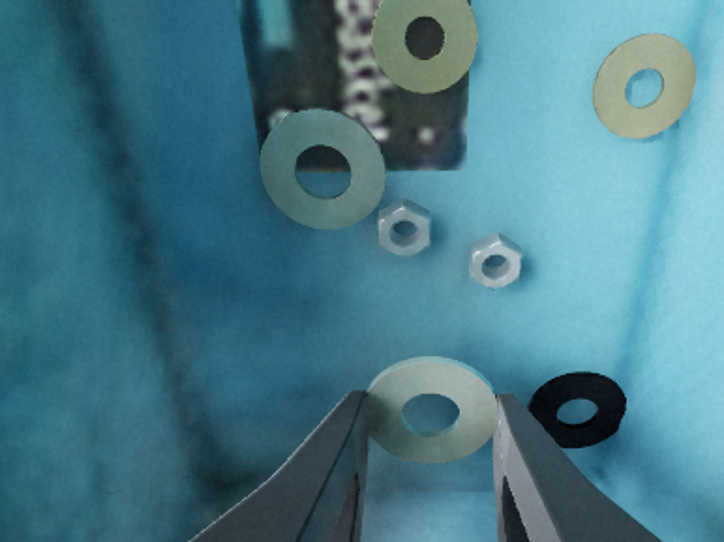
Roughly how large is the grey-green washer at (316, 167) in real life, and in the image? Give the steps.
Real size ≈ 2.3 cm
Opposite edges: (261, 167), (385, 167)
Size in the image = 385 - 261 = 124 px
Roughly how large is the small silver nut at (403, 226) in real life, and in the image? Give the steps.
Real size ≈ 1.2 cm
Opposite edges: (402, 198), (406, 258)
Size in the image = √((406 - 402)² + (258 - 198)²) = 60 px
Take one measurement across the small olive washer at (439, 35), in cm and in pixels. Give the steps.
Real size ≈ 1.8 cm
Opposite edges: (371, 35), (478, 35)
Size in the image = 478 - 371 = 107 px
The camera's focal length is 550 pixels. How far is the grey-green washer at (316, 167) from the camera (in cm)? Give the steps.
Depth = focal length × real size / size in the image = 550 × 2.3 / 124 = 10.2 cm
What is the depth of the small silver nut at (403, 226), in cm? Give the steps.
Depth = focal length × real size / size in the image = 550 × 1.2 / 60 = 11.0 cm
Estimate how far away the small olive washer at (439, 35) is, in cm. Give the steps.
Depth = focal length × real size / size in the image = 550 × 1.8 / 107 = 9.3 cm
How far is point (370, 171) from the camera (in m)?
0.104
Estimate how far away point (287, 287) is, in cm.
11.9
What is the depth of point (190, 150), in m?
0.104
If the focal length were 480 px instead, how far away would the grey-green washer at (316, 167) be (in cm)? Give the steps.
Depth = focal length × real size / size in the image = 480 × 2.3 / 124 = 8.9 cm
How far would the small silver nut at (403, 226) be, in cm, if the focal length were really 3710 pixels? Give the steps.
Depth = focal length × real size / size in the image = 3710 × 1.2 / 60 = 74.2 cm
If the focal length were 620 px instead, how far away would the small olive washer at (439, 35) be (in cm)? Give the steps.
Depth = focal length × real size / size in the image = 620 × 1.8 / 107 = 10.4 cm
